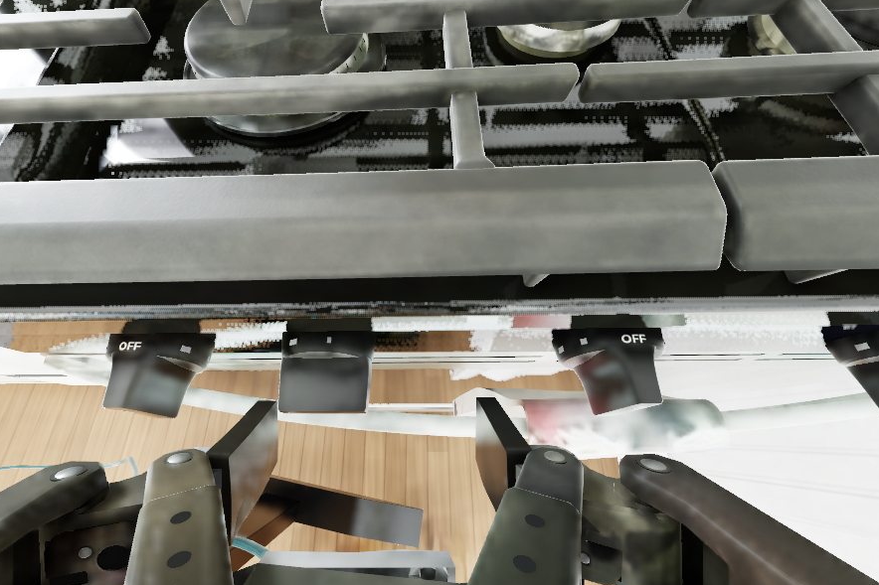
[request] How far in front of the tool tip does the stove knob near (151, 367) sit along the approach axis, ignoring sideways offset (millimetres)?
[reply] 52 mm.
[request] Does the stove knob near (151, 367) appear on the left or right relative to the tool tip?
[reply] Left.
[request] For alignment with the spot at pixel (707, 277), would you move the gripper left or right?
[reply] Right.
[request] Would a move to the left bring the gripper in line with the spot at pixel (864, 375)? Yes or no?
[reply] No.
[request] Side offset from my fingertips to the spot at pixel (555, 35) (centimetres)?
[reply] 10.1 cm right.
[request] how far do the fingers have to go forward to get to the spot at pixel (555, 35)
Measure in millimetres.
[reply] 74 mm.
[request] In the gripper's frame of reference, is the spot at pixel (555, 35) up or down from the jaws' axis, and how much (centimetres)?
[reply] 19.6 cm up.
